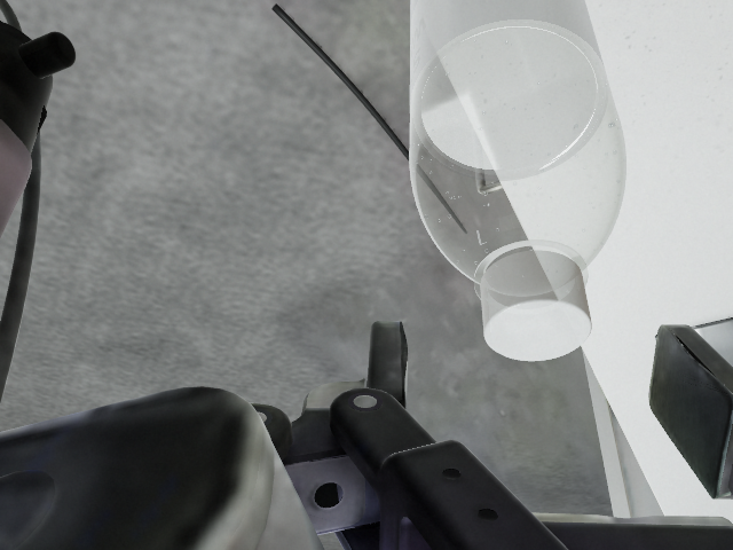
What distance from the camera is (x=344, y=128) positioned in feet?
5.251

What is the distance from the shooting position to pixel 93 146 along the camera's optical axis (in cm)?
166.9

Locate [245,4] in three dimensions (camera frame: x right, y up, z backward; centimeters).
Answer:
(-23.1, 51.7, -138.2)

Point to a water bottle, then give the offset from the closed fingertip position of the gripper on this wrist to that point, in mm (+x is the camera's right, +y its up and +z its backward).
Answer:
[487,175], offset (-2, 47, -37)

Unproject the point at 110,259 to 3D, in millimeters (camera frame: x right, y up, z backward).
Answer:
(-698, 42, -1976)

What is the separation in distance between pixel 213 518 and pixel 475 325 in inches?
82.88

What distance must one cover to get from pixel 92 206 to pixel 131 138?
273 millimetres

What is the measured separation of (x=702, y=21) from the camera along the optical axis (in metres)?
0.442

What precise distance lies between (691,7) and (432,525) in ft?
1.438

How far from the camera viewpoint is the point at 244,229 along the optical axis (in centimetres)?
186.2

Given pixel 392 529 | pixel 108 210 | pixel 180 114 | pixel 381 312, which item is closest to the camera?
pixel 392 529

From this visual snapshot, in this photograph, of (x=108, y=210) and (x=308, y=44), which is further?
(x=108, y=210)

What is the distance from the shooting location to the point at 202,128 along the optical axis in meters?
1.618

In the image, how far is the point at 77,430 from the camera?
0.258 feet

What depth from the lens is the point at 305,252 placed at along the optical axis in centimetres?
192.0

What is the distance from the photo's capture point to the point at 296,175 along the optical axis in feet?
5.620

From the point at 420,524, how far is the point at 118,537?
42mm

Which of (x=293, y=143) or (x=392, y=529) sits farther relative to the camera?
(x=293, y=143)
